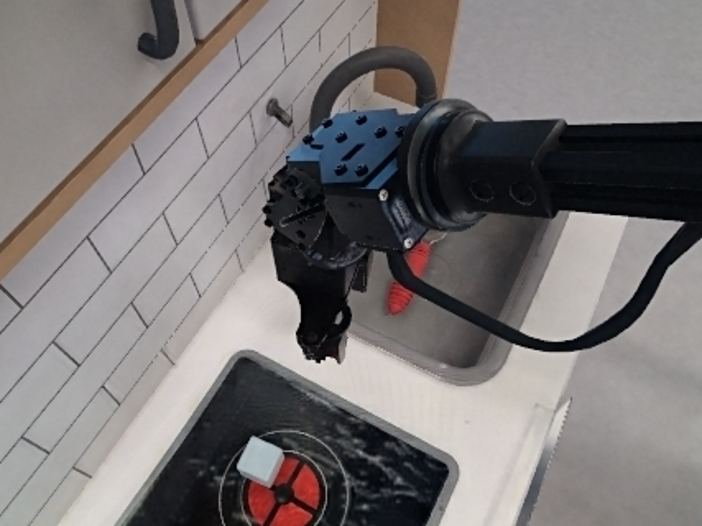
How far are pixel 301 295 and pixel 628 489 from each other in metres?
0.805

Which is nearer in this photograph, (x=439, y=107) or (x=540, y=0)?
(x=439, y=107)

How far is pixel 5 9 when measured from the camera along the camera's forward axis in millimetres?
155

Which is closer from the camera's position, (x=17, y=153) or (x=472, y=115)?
(x=17, y=153)

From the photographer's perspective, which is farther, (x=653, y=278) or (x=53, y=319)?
(x=53, y=319)

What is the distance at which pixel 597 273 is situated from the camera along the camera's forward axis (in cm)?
52.3

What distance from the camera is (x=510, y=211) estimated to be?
0.206m

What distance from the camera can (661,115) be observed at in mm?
1351

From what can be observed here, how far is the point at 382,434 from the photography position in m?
0.445

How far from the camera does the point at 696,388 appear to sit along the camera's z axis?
1023 millimetres

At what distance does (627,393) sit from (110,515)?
0.872 m

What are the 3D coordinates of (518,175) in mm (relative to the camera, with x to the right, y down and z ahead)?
(53, -28, 191)

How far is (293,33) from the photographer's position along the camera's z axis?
1.410 ft

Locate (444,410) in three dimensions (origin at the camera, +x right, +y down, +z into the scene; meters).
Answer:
(0.071, 0.112, 0.459)

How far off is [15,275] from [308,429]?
24.0 centimetres

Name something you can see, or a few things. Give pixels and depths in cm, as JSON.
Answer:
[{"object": "cube", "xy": [262, 456], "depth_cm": 41.2}]

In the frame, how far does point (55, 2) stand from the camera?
16.7 centimetres

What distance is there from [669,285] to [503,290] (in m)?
0.697
